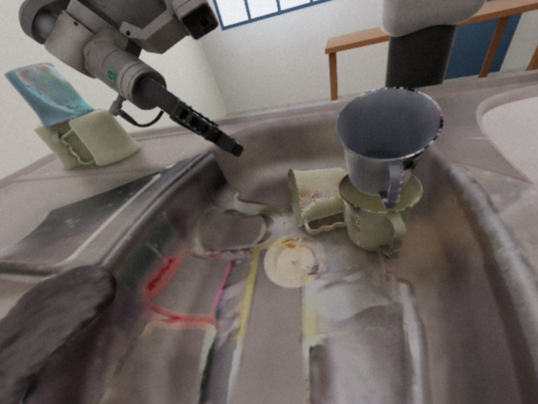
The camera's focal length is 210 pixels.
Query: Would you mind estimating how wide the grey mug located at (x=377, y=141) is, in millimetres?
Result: Approximately 86 millimetres
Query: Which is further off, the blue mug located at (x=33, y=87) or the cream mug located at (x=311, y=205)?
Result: The blue mug
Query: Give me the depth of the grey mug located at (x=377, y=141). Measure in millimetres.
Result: Approximately 261 millimetres
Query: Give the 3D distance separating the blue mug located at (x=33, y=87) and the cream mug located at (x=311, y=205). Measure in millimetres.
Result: Approximately 493 millimetres
